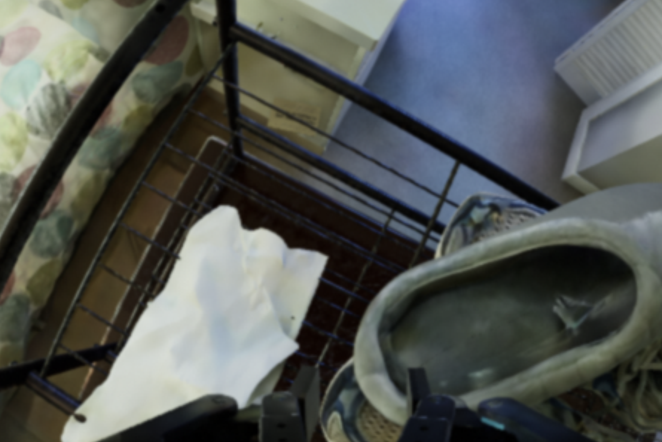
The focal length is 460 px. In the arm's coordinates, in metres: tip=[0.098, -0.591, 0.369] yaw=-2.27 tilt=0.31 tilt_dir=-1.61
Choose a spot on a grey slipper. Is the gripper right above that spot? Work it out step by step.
Grey slipper: pixel (485, 335)
Going straight down, the gripper lands at: (294, 331)
Gap right in the picture: about 0.074 m
Gap up in the picture: about 0.019 m
Picture right, in the arm's axes = (cos(yaw), sin(yaw)) = (cos(-2.27), sin(-2.27)) = (-0.644, -0.765)
Picture up, in the arm's axes = (-sin(yaw), cos(yaw)) = (0.765, -0.644)
Move = gap right * picture right + gap up * picture up = 0.074 * (-0.644, -0.765) + 0.019 * (0.765, -0.644) = (-0.033, -0.069) m
Goal = tip + move = (0.098, -0.591) + (-0.033, -0.069) = (0.065, -0.660) m
Distance to move = sqrt((-0.033)^2 + (-0.069)^2) = 0.076 m
Lined up (within 0.02 m)? 0.076 >= 0.02, so no
